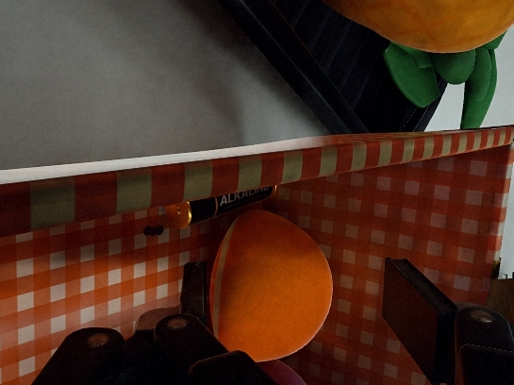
does the point at (377, 289) fall within 0.035 m of gripper tips
(yes/no)

no

What lateral offset separates the point at (416, 80) from the gripper's fingertips, in metres? Leave out the unit. Count right as positive.

+0.09

Check: the point at (209, 45) lies to the left of the end effector? (yes/no)

yes

What's the remaining forward stroke to the point at (416, 80), in metres? Leave out the unit.

0.11

Tell me the along-axis distance from the gripper's tips to the point at (209, 45). Report lengths in metres. Leave out the unit.

0.04

